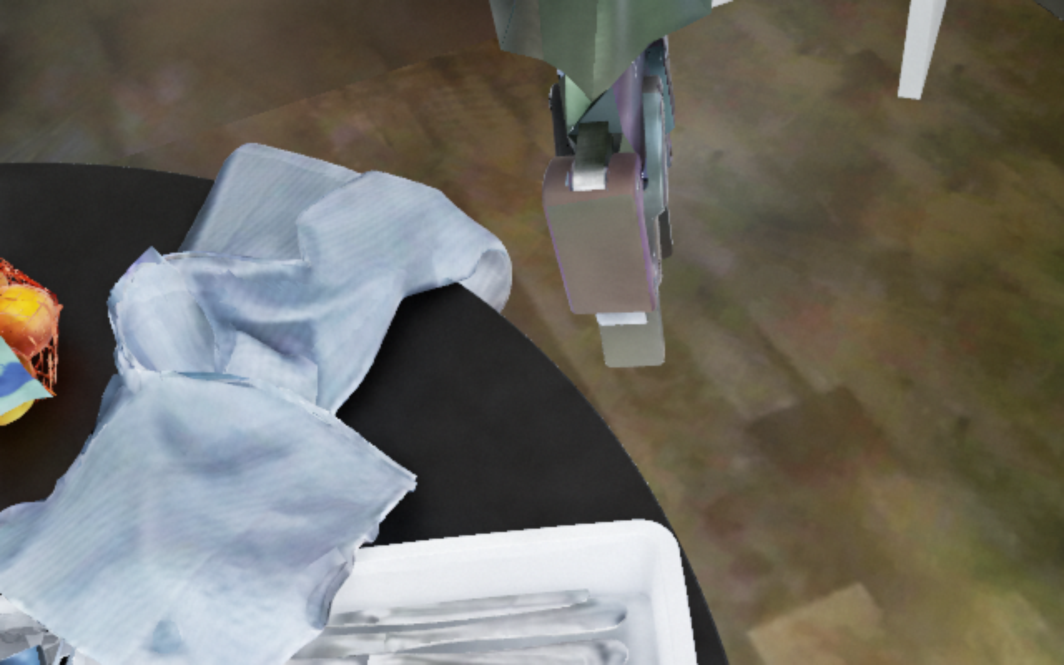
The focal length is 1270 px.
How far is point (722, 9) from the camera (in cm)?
231.3
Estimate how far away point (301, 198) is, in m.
0.868
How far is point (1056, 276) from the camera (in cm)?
176.5
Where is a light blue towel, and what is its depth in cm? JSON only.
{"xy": [241, 516], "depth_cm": 61.6}
